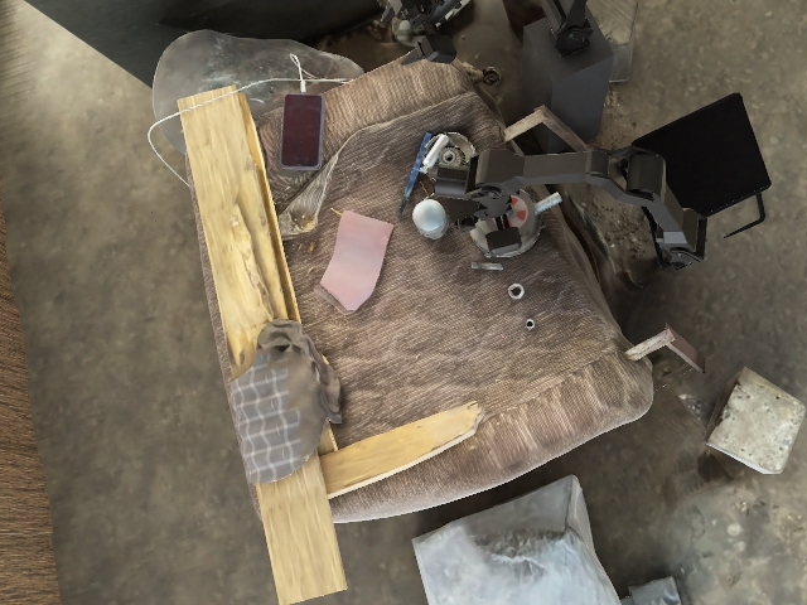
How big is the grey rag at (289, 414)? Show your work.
Physical size ≈ 27.0 cm
Edge pixels: (270, 321), (300, 466)
Size in pixels = √((300 - 270)² + (466 - 321)²) = 148 px
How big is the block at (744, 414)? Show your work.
Physical size ≈ 18.9 cm
Edge pixels: (717, 401), (794, 440)
Size in pixels = √((794 - 717)² + (440 - 401)²) = 86 px
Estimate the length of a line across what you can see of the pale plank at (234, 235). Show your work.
Physical size ≈ 12.2 cm
Edge pixels: (205, 241), (268, 229)
Size in pixels = √((268 - 205)² + (241 - 229)²) = 64 px
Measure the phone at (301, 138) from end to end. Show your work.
Physical size ≈ 15.7 cm
Edge pixels: (299, 170), (304, 93)
Size in pixels = √((304 - 299)² + (170 - 93)²) = 77 px
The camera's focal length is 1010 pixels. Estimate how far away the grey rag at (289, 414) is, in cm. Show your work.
Depth = focal length · physical size / size in pixels = 1010 · 27.0 / 148 = 184.3 cm
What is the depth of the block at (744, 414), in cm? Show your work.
Depth = focal length · physical size / size in pixels = 1010 · 18.9 / 86 = 222.0 cm
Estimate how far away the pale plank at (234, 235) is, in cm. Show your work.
Depth = focal length · physical size / size in pixels = 1010 · 12.2 / 64 = 192.5 cm
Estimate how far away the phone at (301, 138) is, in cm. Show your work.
Depth = focal length · physical size / size in pixels = 1010 · 15.7 / 77 = 205.9 cm
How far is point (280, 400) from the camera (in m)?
1.809
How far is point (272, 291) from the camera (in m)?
1.888
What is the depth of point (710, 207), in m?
2.180
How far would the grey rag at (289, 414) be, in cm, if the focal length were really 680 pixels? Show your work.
Depth = focal length · physical size / size in pixels = 680 · 27.0 / 148 = 124.1 cm
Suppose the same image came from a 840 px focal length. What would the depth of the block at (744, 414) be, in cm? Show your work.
Depth = focal length · physical size / size in pixels = 840 · 18.9 / 86 = 184.6 cm
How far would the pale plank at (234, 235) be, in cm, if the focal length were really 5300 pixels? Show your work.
Depth = focal length · physical size / size in pixels = 5300 · 12.2 / 64 = 1010.3 cm
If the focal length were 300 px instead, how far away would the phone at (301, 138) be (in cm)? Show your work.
Depth = focal length · physical size / size in pixels = 300 · 15.7 / 77 = 61.2 cm
